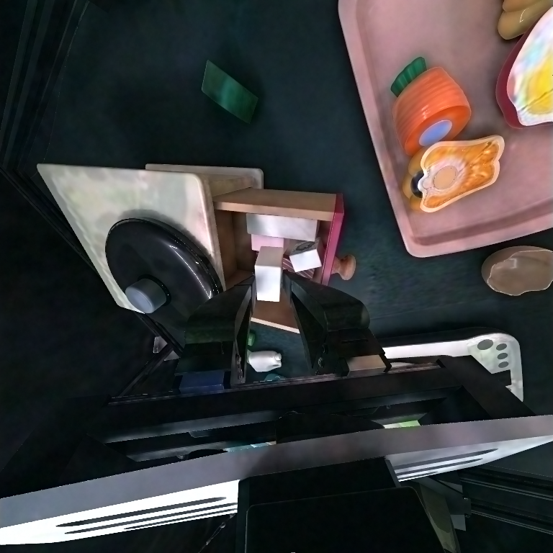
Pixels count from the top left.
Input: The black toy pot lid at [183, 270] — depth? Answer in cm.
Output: 12.9 cm
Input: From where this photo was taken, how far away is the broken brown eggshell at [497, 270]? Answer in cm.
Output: 17.3 cm
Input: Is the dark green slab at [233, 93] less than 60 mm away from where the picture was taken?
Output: No
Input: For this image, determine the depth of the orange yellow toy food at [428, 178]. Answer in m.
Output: 0.135 m
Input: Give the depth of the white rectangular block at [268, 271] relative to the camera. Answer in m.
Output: 0.129 m
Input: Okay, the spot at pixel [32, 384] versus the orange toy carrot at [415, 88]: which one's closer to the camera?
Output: The orange toy carrot at [415, 88]
